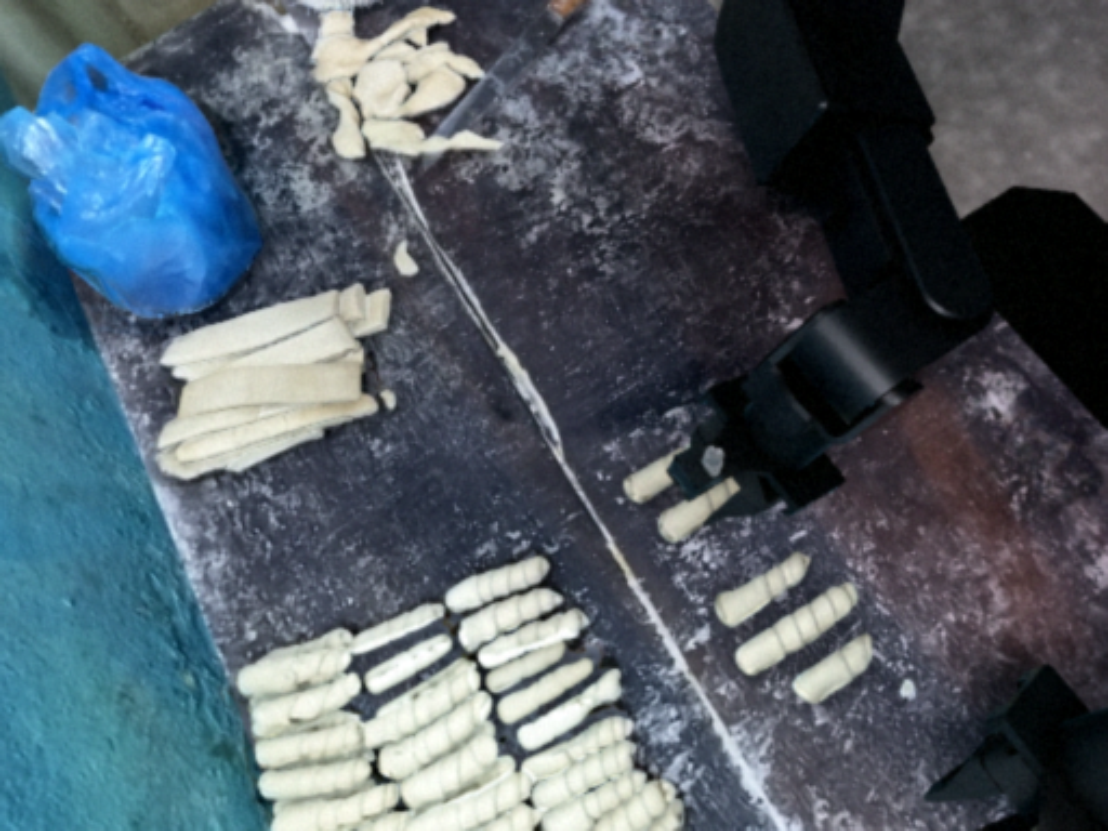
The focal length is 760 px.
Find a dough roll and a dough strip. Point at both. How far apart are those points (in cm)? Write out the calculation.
Dough roll: at (420, 717), depth ≈ 56.8 cm
Dough strip: at (323, 386), depth ≈ 66.7 cm
Gap in the image plane ≈ 27.1 cm
Depth gap = 66.7 − 56.8 = 9.9 cm
Total distance = √(gap in the image plane² + depth gap²) = √(27.1² + 9.9²) = 28.9 cm
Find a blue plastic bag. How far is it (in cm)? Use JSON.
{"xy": [143, 200], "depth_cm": 59.5}
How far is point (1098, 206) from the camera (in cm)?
144.3
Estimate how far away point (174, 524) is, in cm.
68.7
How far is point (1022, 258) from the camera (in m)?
1.18
